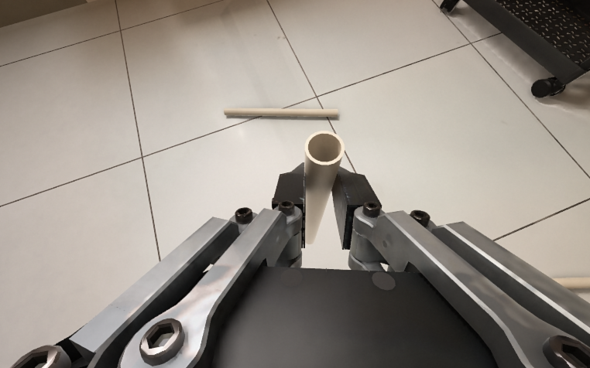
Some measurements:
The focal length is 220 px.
Question: How far would I have to move to get from the black rolling cart near <492, 7> to pixel <511, 324> in a straight line, in millimeters?
Answer: ~724 mm.

Question: From this vantage point, how far off is the beige pole near <334, 114>, in millimeters?
Answer: ~476 mm.

Question: Of the two, the black rolling cart near <492, 7> and pixel <511, 324>, which is closest to the camera?
Answer: Pixel <511, 324>.

